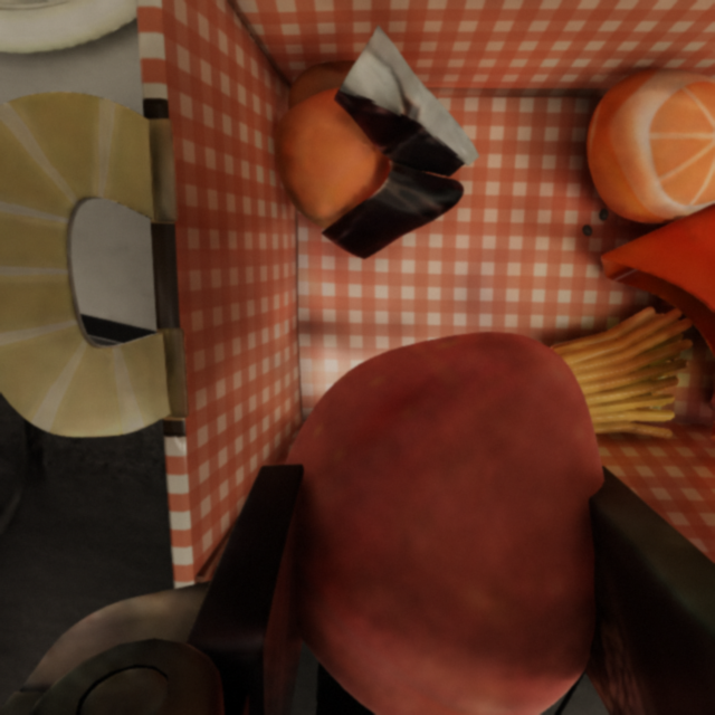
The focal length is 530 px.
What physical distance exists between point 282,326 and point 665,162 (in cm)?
14.1

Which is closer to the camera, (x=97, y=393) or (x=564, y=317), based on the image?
(x=97, y=393)

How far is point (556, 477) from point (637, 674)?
0.068 feet

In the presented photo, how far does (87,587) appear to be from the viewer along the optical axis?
123.5 cm

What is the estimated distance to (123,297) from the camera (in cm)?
22.8

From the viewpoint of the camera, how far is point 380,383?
0.244 feet

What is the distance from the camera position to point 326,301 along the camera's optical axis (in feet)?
0.719

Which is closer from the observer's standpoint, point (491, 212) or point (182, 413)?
point (182, 413)

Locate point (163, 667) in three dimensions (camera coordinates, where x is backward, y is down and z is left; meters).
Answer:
(-0.036, 0.021, 0.013)

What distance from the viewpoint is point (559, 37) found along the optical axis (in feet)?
0.540

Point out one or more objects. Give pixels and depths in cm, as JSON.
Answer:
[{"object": "yellow toy food", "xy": [611, 391], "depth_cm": 20.8}, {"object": "red stuffed toy", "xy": [461, 559], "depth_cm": 5.8}]

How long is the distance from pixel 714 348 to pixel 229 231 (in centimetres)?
17.9

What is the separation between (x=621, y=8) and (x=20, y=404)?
0.629 feet

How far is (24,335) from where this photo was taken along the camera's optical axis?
121 millimetres

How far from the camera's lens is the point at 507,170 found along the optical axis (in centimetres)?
21.0

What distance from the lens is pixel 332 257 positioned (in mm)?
216

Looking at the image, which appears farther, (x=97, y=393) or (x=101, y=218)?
(x=101, y=218)

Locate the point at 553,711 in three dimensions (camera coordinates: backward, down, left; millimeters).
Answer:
(-1303, 871, -483)
